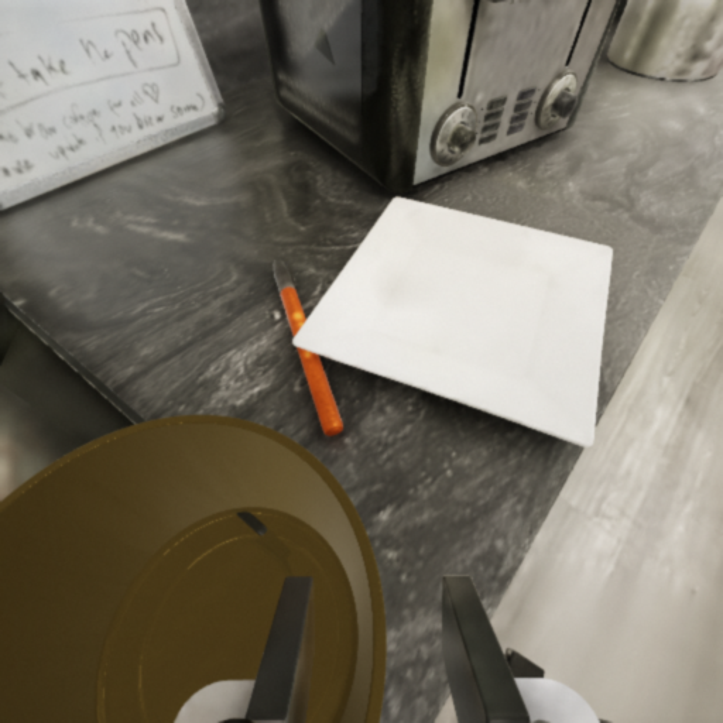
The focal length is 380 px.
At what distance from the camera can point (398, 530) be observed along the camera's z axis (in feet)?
0.633

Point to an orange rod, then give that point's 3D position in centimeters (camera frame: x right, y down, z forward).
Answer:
(314,365), at (-3.0, 0.2, 23.9)

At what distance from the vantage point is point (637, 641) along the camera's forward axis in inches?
33.97

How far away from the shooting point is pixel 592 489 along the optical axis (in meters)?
1.067

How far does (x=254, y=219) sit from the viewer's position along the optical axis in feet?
1.158

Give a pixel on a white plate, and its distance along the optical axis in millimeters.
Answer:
(468, 284), 288 millimeters

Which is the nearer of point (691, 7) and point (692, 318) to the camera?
point (691, 7)

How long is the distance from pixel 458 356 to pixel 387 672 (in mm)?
168

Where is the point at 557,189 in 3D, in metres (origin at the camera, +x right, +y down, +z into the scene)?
(0.197, -0.173, 0.384)

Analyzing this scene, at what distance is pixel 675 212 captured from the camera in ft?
1.181

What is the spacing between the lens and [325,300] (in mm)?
265

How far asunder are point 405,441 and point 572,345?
12.6 cm

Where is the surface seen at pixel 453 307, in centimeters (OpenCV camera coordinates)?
(6.6, -3.9, 27.4)

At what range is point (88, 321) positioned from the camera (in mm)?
277

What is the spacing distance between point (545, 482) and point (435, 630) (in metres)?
0.094

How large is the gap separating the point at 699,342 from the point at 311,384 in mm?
1706

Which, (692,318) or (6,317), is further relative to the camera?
(692,318)

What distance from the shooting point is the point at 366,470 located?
211mm

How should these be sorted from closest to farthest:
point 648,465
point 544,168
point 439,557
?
point 439,557 < point 544,168 < point 648,465
